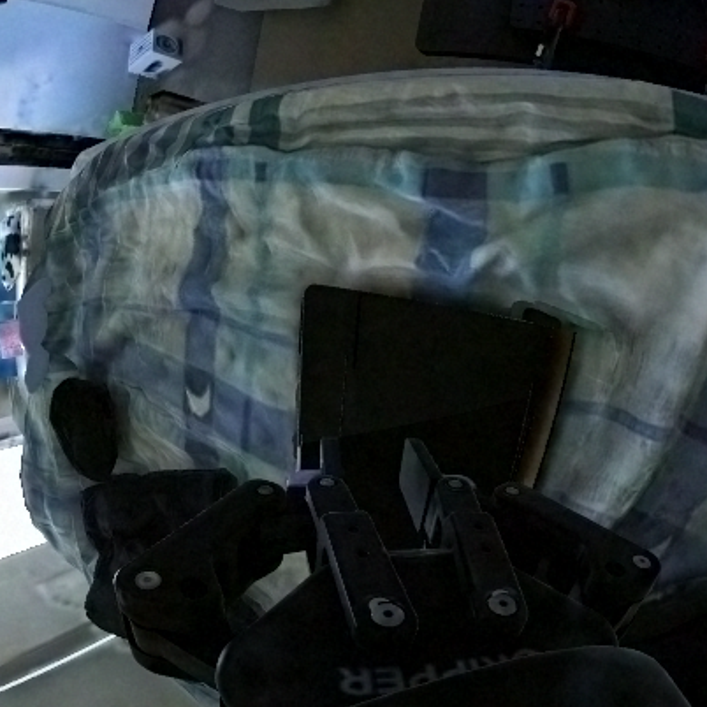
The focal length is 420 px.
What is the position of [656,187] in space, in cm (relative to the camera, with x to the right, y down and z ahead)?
(21.1, -11.3, 22.6)

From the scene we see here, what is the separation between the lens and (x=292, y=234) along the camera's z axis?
39.8cm

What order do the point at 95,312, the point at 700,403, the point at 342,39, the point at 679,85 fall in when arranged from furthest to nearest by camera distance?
the point at 342,39 → the point at 95,312 → the point at 679,85 → the point at 700,403

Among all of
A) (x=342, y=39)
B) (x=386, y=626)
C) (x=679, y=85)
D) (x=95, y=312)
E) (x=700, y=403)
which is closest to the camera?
(x=386, y=626)

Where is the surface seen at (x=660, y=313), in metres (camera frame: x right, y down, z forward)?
(0.222, -0.029, 0.251)

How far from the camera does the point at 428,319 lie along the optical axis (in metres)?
0.337

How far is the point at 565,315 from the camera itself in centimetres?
29.9

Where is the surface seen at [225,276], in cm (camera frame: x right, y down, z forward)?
(-14.3, -8.7, 46.1)

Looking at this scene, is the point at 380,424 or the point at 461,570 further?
the point at 380,424

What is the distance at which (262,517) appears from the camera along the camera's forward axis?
10.5 cm

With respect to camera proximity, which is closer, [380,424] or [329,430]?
[380,424]

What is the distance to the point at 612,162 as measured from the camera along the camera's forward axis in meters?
0.242

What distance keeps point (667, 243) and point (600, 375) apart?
10.9 cm

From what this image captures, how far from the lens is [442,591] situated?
0.268 ft

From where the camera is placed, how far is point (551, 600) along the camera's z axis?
77mm

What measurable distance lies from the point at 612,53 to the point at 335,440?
22.10 inches

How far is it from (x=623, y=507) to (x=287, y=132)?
456 millimetres

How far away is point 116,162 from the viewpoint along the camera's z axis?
1.830ft

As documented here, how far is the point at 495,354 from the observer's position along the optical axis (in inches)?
12.44

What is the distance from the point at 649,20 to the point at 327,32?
145.4 centimetres

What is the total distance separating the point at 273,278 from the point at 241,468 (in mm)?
254

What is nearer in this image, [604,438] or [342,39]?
[604,438]

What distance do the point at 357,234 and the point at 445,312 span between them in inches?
4.17
